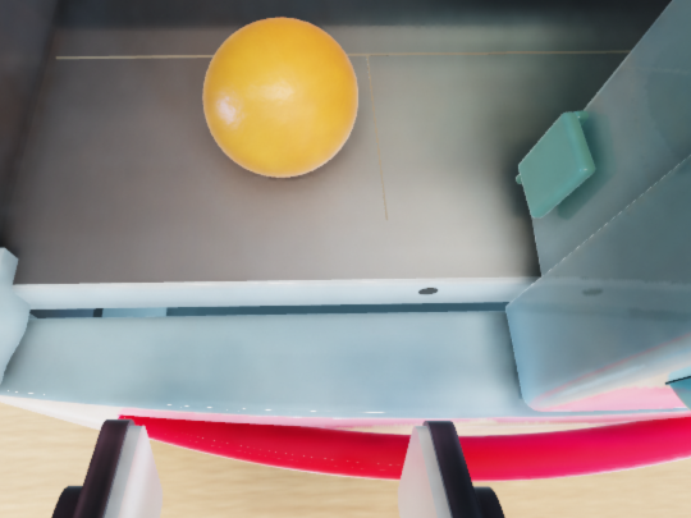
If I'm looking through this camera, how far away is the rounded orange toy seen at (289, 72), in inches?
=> 5.5
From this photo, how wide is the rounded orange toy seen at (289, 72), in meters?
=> 0.047
